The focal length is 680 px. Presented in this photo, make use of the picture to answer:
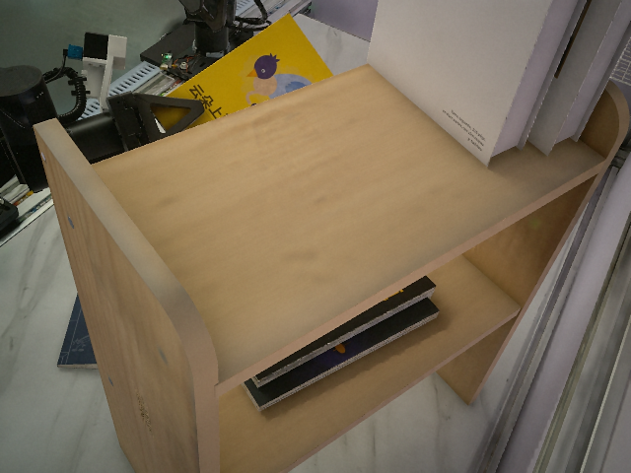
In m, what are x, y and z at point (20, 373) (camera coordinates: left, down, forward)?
(0.363, 0.169, 0.832)

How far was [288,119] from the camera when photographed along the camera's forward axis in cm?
53.9

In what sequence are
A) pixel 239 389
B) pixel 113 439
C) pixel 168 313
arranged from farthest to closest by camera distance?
1. pixel 113 439
2. pixel 239 389
3. pixel 168 313

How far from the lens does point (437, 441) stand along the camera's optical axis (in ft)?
2.721

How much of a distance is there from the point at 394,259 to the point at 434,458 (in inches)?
17.63

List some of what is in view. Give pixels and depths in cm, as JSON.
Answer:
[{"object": "dark book", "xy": [400, 326], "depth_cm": 66.3}, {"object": "wooden shelf", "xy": [347, 192], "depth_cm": 49.3}]

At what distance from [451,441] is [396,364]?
0.796 ft

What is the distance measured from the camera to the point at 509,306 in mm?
707

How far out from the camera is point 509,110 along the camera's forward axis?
0.485 meters

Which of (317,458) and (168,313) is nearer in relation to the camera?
(168,313)

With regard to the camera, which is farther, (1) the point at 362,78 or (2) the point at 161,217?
(1) the point at 362,78

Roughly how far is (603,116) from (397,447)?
1.537 ft

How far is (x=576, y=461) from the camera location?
0.418m

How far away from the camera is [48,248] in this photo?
37.95 inches

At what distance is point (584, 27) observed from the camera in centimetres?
47.0

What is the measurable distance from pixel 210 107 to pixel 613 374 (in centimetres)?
52.1

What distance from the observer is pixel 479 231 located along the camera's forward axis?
0.482 metres

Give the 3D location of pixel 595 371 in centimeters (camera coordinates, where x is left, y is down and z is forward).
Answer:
(-18.8, 9.0, 45.3)
